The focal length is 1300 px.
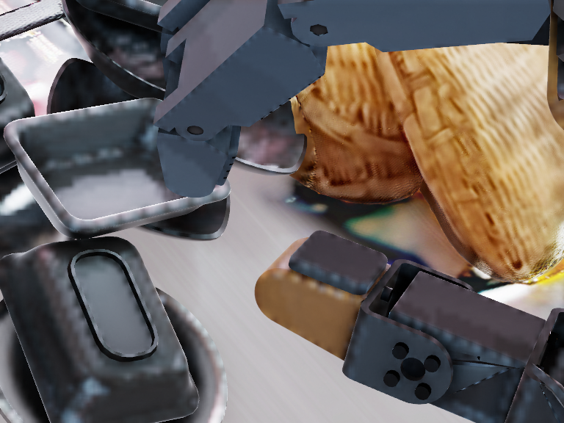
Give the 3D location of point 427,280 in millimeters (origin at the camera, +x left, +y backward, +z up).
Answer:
(-38, -340, -18)

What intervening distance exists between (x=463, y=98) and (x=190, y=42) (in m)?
0.39

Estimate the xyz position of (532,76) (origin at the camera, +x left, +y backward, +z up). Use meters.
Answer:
(-0.138, -0.718, 0.075)

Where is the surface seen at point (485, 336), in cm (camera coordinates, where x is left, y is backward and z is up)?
(-5.0, -32.0, -3.1)

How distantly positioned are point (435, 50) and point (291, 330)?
37.3cm

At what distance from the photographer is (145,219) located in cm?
58.6

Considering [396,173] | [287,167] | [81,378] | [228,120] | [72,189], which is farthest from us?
[396,173]

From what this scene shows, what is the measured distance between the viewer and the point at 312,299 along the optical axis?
1.080ft

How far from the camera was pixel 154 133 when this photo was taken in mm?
631

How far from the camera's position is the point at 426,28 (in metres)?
0.27

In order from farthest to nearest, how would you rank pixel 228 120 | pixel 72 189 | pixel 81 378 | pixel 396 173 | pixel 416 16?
pixel 396 173
pixel 72 189
pixel 81 378
pixel 228 120
pixel 416 16

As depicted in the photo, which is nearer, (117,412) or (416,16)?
(416,16)

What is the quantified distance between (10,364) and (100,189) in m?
0.10

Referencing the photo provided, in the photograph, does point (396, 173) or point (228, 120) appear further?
point (396, 173)

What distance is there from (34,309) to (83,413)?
0.05 meters

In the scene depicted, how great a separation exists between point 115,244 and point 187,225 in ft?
0.23

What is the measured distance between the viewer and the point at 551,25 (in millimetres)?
287

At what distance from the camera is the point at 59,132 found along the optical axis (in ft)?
1.96

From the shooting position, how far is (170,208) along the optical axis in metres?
0.58

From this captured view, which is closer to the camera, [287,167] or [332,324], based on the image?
[332,324]

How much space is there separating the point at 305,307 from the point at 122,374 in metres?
0.21

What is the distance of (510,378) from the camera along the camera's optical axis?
0.32 m

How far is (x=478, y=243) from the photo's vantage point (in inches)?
27.31
